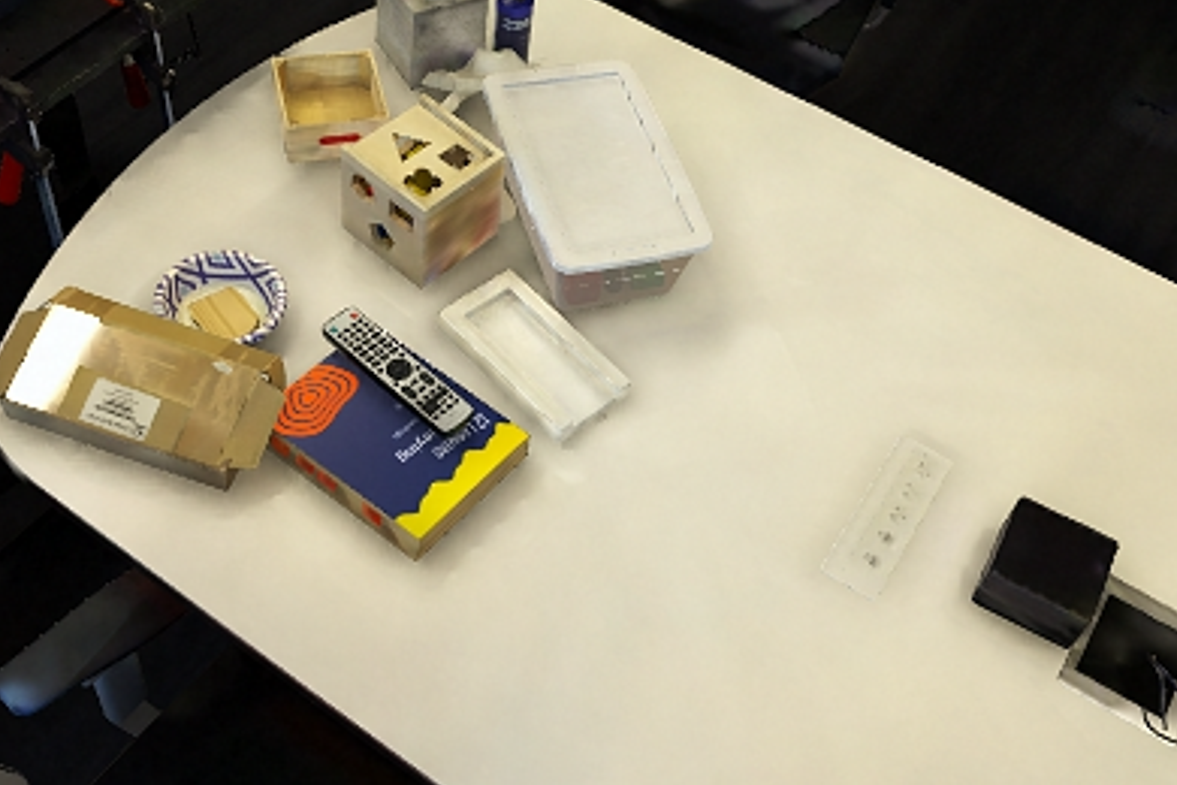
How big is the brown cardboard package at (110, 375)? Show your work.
True size ~ 31.2 cm
Endpoints: (6, 340), (271, 430)
Size in pixels = sqrt((271 - 6)**2 + (430 - 340)**2) = 280 px
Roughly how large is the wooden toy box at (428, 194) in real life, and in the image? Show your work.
True size ~ 20.2 cm
Endpoints: (362, 142), (487, 241)
Size in pixels = sqrt((487 - 362)**2 + (241 - 142)**2) = 159 px
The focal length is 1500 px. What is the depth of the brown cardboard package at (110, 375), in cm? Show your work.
Depth = focal length * true size / size in pixels = 1500 * 31.2 / 280 = 167.1 cm
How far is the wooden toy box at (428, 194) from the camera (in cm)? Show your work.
Depth = focal length * true size / size in pixels = 1500 * 20.2 / 159 = 190.6 cm
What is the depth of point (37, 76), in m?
1.76
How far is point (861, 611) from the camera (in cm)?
167.2
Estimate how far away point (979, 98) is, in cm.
339.6
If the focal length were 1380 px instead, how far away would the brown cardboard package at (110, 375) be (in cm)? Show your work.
Depth = focal length * true size / size in pixels = 1380 * 31.2 / 280 = 153.8 cm
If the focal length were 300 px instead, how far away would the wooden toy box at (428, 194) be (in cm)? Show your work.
Depth = focal length * true size / size in pixels = 300 * 20.2 / 159 = 38.1 cm
